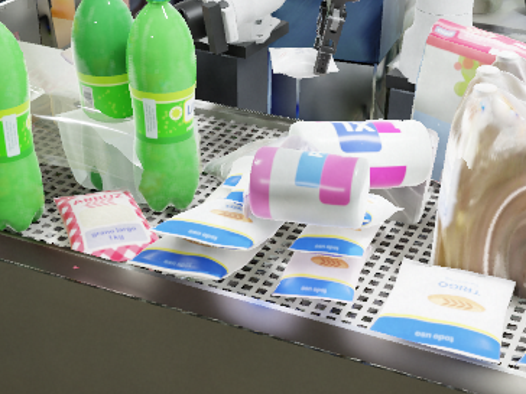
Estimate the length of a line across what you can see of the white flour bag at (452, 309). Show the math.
Physical size ≈ 14.9 cm
Endpoints: (388, 296), (504, 321)
Apparent size = √((504 − 388)² + (321 − 296)²) = 119 px
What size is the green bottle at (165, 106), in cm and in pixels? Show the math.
Physical size ≈ 31.3 cm
Endpoints: (155, 1), (175, 207)
Apparent size = √((175 − 155)² + (207 − 1)²) = 207 px
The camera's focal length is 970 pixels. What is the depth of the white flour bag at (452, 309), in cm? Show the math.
Depth = focal length × physical size / apparent size = 970 × 14.9 / 119 = 121.5 cm
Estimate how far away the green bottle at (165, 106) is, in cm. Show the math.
Depth = focal length × physical size / apparent size = 970 × 31.3 / 207 = 146.7 cm
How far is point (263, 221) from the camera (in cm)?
132.4
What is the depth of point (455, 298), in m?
1.238
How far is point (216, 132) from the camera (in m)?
1.799
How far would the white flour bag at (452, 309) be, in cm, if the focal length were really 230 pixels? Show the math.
Depth = focal length × physical size / apparent size = 230 × 14.9 / 119 = 28.8 cm
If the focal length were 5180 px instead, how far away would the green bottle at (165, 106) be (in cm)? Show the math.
Depth = focal length × physical size / apparent size = 5180 × 31.3 / 207 = 783.3 cm
